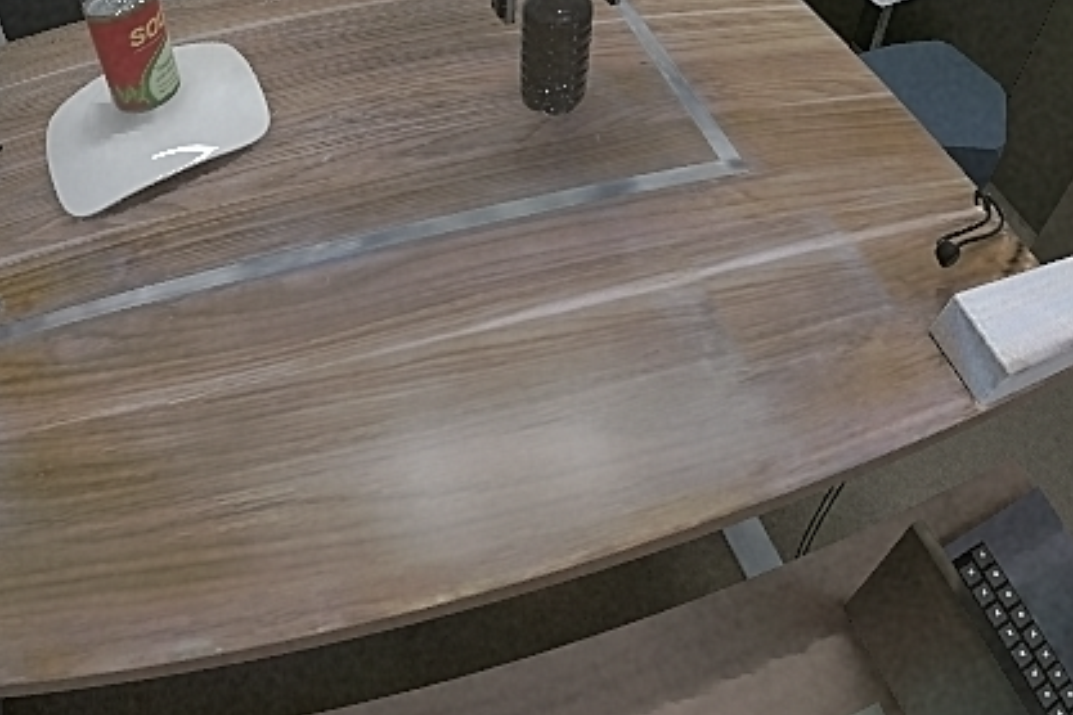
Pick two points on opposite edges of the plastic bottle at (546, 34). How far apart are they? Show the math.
Actual size: about 5.7 cm
Edge pixels: (519, 34), (591, 34)
Size in pixels = 591 - 519 = 72 px
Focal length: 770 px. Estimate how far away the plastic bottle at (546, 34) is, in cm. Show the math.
Distance from the camera = focal length * actual size / size in pixels = 770 * 5.7 / 72 = 61.0 cm
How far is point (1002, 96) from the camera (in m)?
1.61
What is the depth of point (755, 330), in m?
0.52
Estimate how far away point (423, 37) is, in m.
0.71
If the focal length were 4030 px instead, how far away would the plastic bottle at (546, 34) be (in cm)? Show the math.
Distance from the camera = focal length * actual size / size in pixels = 4030 * 5.7 / 72 = 319.0 cm
